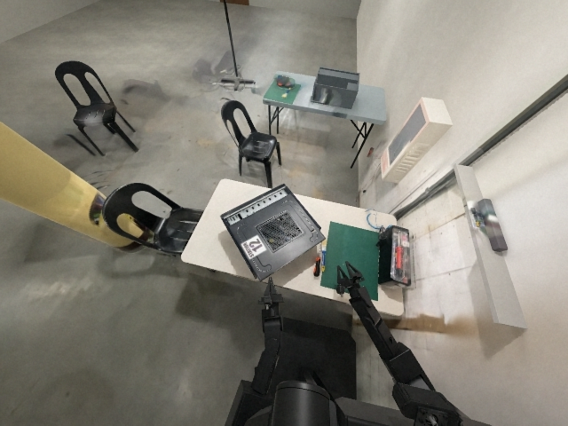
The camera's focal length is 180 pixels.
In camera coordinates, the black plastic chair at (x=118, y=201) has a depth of 116.9 centimetres.
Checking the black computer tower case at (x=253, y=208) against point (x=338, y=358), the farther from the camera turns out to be point (x=338, y=358).
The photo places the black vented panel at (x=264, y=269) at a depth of 83.9 centimetres.
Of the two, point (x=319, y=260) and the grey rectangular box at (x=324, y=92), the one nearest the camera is point (x=319, y=260).
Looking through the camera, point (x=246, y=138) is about 202.1 centimetres away.
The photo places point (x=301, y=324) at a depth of 132.9 centimetres.
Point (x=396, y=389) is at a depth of 34.0 centimetres.
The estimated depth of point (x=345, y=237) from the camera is 111.5 centimetres.
